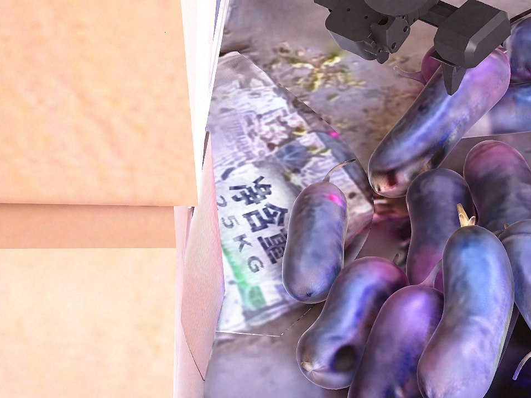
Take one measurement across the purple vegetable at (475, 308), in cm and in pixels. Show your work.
Actual span ≈ 5.5 cm
Endpoints: (444, 301), (511, 316)
Apparent span = √((511 − 444)² + (316 − 301)²) = 69 px
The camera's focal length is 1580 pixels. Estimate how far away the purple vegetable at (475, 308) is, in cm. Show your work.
Depth = focal length × actual span / apparent span = 1580 × 5.5 / 69 = 125.9 cm
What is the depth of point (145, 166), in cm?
92.0
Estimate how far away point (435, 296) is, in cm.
129.3
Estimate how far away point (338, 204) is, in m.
1.43
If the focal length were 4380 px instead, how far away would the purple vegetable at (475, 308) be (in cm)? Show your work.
Depth = focal length × actual span / apparent span = 4380 × 5.5 / 69 = 349.1 cm
